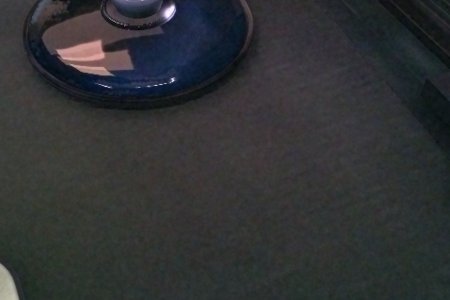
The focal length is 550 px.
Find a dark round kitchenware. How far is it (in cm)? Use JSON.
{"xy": [152, 34], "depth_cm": 26.2}
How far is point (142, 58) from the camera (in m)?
0.252
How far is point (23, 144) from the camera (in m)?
0.232
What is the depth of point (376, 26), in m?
0.300
